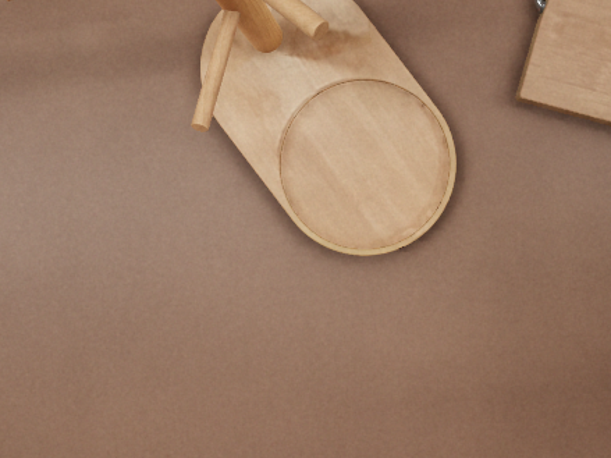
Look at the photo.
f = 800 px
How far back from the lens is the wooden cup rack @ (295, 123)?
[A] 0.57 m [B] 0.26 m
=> A
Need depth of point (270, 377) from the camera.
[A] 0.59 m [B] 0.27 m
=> A
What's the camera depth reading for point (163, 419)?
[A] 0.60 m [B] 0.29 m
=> A
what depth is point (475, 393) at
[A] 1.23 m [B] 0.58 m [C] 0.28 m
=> B
